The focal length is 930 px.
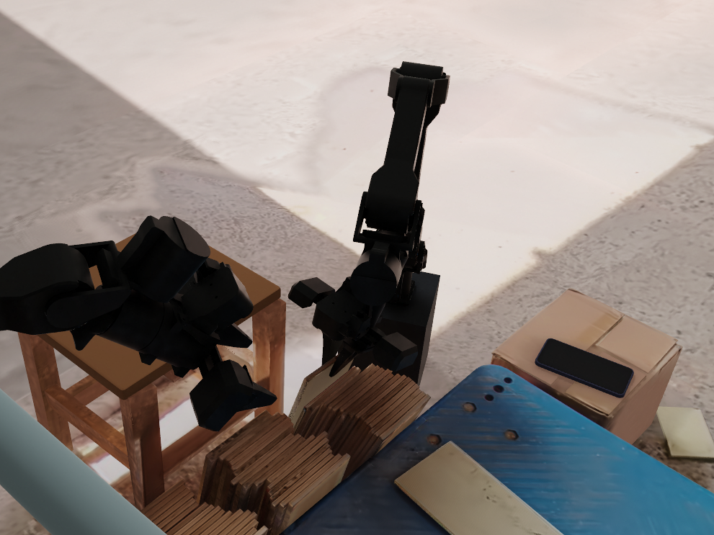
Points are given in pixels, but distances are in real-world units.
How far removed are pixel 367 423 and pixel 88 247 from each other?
517 mm

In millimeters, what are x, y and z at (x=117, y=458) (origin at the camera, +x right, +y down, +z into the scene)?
(-337, 269, 1308)

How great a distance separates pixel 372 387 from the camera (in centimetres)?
130.3

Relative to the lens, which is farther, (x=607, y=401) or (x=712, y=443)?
(x=712, y=443)

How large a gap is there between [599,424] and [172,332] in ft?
2.439

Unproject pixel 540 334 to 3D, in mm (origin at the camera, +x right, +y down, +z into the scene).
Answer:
(293, 107, 1502)

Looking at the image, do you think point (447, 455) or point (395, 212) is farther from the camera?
point (447, 455)

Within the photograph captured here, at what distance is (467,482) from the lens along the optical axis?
4.055 feet

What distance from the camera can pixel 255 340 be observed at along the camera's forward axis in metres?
1.392

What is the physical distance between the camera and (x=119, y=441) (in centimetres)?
129.7

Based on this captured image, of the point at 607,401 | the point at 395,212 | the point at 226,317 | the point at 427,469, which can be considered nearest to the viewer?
the point at 226,317

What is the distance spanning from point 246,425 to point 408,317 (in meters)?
0.389

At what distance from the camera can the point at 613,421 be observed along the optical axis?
1389 millimetres

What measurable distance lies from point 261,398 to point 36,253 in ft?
0.877

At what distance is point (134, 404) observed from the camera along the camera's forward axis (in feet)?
3.901

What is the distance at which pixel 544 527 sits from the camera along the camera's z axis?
3.908 ft

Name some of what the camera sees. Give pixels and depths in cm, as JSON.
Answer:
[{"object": "pale yellow board", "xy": [682, 443], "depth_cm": 158.2}, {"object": "phone", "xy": [558, 353], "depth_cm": 145.5}, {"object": "dark brown board", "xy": [205, 493], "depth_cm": 121.7}]

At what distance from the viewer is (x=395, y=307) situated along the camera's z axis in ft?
4.999
